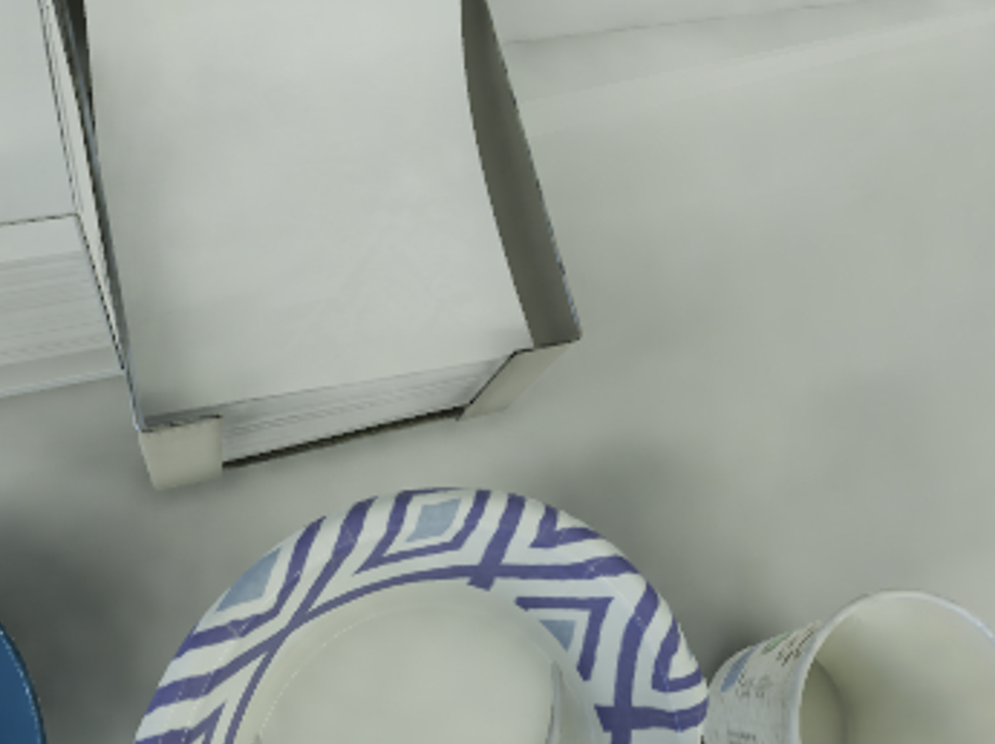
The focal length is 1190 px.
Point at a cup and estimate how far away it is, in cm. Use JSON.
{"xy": [832, 707], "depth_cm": 47.7}
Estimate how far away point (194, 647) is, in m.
0.289
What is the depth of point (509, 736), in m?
0.339
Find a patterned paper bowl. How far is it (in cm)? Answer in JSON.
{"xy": [373, 644], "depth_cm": 33.5}
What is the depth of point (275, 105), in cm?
40.7
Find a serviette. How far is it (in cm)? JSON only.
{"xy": [220, 108], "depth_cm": 40.1}
